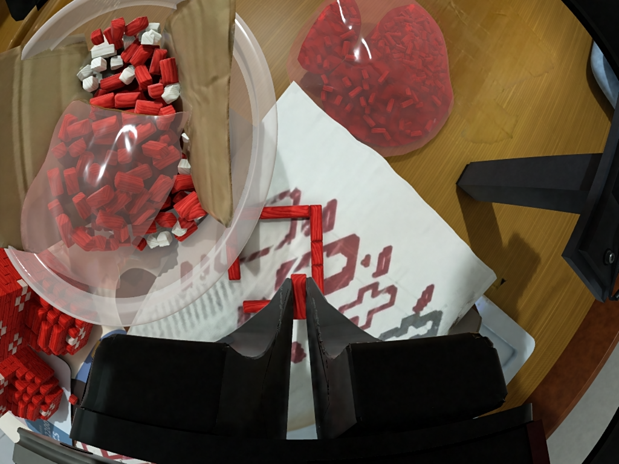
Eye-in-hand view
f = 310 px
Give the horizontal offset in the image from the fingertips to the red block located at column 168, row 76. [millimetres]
About 72 millimetres left.

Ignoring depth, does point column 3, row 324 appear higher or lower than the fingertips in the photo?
Point column 3, row 324 is lower in the photo.

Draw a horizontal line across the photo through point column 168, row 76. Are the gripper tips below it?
Yes.

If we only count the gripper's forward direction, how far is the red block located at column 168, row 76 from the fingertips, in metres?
Roughly 0.084 metres.

